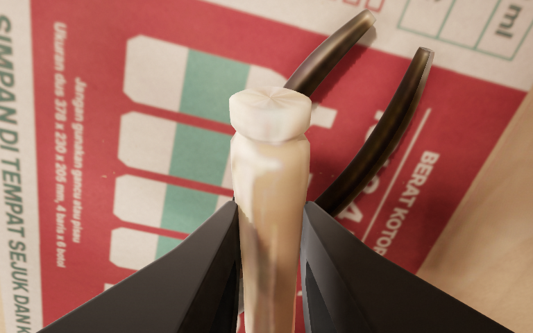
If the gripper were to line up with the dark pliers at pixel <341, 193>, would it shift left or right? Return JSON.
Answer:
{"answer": "right"}
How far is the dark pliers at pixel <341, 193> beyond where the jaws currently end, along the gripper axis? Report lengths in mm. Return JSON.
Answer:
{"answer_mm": 45}
